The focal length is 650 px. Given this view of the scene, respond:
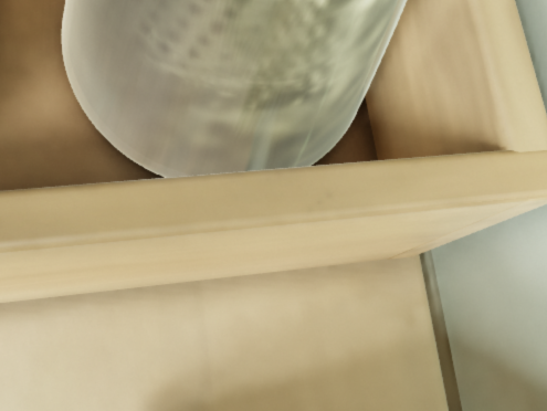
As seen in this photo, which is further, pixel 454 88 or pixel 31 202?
pixel 454 88

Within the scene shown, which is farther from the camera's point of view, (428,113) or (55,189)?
(428,113)

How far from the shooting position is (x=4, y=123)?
120 millimetres

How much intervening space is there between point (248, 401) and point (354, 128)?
5.9 centimetres

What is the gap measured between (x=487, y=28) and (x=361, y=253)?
4.6cm

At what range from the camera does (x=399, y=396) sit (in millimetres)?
134

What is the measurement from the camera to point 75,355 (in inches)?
4.76

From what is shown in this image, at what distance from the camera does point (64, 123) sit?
122 millimetres

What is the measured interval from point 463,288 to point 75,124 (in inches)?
3.29

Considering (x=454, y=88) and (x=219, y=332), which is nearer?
(x=454, y=88)

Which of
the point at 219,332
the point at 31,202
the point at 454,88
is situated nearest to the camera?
the point at 31,202

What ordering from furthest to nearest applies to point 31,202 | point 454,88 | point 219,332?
point 219,332, point 454,88, point 31,202

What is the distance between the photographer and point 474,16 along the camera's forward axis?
0.324ft

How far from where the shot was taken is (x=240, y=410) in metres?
0.126

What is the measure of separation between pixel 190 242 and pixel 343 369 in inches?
2.34

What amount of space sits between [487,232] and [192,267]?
0.056 metres

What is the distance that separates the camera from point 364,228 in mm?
96

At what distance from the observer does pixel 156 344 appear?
4.92 inches

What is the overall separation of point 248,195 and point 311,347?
0.193ft

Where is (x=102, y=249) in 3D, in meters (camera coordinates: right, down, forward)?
(-0.022, 0.006, 0.082)

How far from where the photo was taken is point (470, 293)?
131 mm

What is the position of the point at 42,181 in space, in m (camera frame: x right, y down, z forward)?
(-0.043, -0.004, 0.119)

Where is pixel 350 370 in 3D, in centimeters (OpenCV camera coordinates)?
(1.5, 3.3, 13.3)
